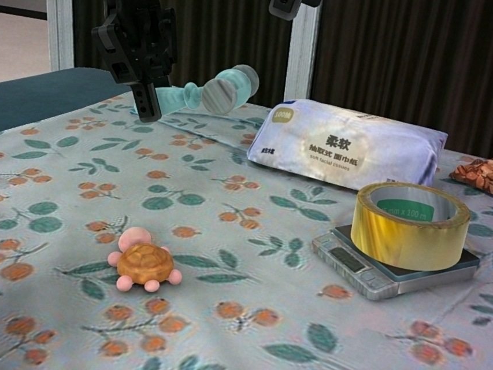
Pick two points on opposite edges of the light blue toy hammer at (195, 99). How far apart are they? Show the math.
Actual size ≈ 10.1 cm
Edge pixels: (160, 109), (258, 82)
Size in pixels = sqrt((258 - 160)^2 + (109 - 82)^2) = 102 px
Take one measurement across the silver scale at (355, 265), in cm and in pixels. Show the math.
Actual size ≈ 12.5 cm
Edge pixels: (316, 252), (454, 282)
Size in pixels = sqrt((454 - 316)^2 + (282 - 252)^2) = 141 px
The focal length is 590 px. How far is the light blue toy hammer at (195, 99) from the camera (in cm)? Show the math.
Distance from the camera = focal length * actual size / size in pixels = 590 * 10.1 / 102 = 58.4 cm
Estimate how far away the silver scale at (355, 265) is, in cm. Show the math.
Distance from the camera = focal length * actual size / size in pixels = 590 * 12.5 / 141 = 52.3 cm
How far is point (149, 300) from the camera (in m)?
0.49
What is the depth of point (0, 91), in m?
1.07
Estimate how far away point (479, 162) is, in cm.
77.7
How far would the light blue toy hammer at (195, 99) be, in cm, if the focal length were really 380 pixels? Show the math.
Distance from the camera = focal length * actual size / size in pixels = 380 * 10.1 / 102 = 37.6 cm
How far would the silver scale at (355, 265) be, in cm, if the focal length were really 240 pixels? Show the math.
Distance from the camera = focal length * actual size / size in pixels = 240 * 12.5 / 141 = 21.3 cm
